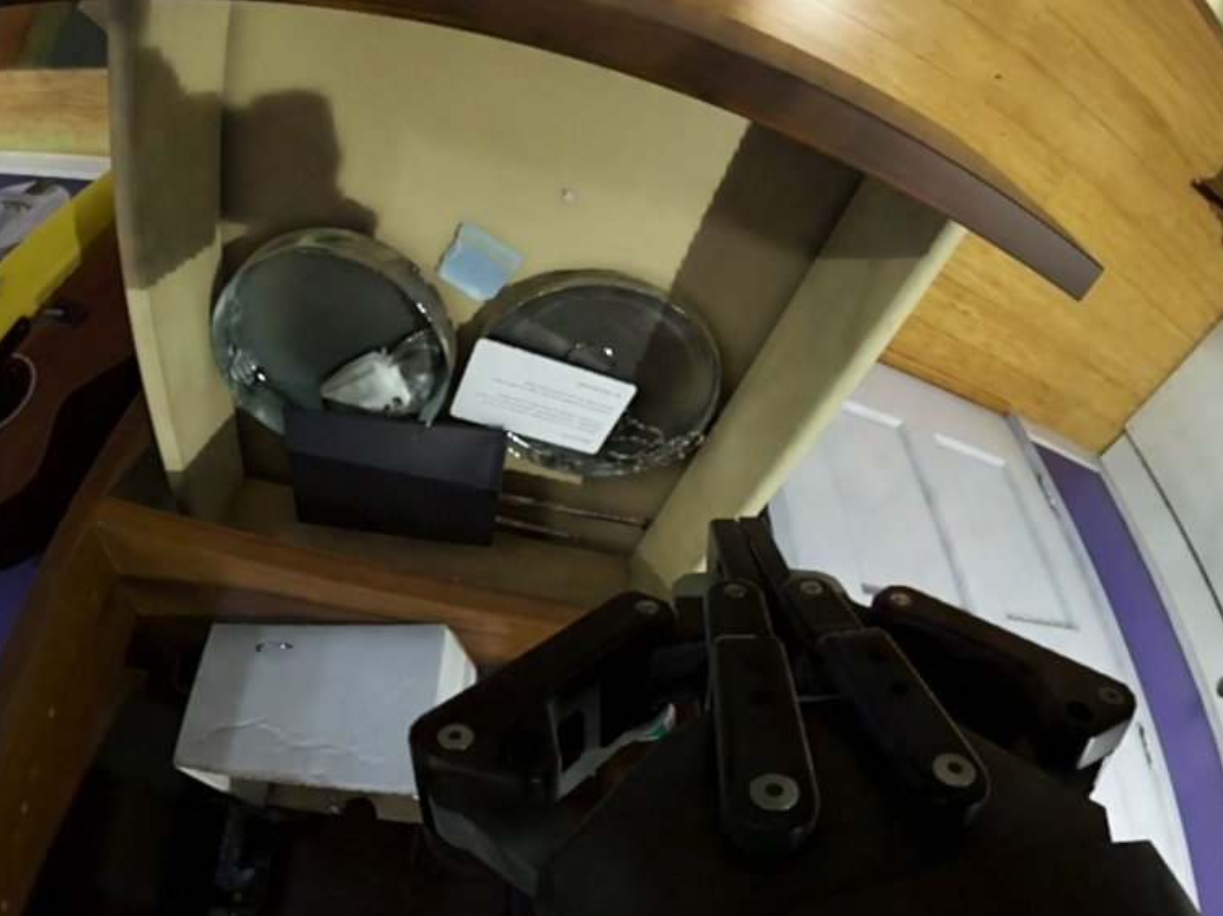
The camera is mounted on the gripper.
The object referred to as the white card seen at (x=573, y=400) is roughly 0.085 meters long.
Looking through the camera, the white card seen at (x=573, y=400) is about 0.331 meters away.
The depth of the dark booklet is 0.353 meters.
